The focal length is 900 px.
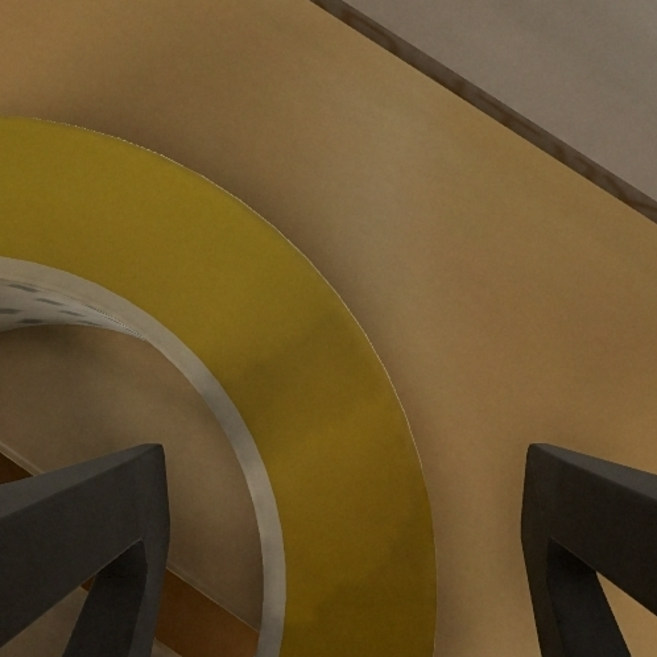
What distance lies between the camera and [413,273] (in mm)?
155

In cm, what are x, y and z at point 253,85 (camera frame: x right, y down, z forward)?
(-1.3, -4.3, 16.0)

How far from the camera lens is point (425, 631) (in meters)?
0.11

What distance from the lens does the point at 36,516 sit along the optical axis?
0.240 feet

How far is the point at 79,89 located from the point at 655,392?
112 millimetres

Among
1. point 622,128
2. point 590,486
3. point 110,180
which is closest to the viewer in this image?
point 590,486

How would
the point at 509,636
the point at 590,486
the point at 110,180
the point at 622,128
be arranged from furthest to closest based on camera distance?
the point at 622,128, the point at 509,636, the point at 110,180, the point at 590,486

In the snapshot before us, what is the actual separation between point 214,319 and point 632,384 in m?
0.08

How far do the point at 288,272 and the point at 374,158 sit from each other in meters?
0.05

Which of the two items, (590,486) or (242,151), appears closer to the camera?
(590,486)

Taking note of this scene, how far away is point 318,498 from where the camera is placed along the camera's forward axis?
0.356 ft

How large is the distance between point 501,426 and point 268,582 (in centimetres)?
5.9

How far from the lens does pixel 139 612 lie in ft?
0.34

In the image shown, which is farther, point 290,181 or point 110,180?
point 290,181

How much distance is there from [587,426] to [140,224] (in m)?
0.08

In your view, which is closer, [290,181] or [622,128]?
[290,181]

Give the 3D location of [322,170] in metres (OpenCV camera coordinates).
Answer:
(-0.001, -0.027, 0.157)

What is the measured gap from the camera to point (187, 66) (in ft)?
0.53

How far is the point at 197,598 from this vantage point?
34.1cm

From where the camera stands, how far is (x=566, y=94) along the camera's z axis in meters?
0.31

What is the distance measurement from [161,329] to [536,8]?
0.22m

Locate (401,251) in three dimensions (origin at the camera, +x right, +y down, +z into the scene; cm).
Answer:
(1.3, -1.3, 15.5)

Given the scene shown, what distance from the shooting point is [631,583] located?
0.08m
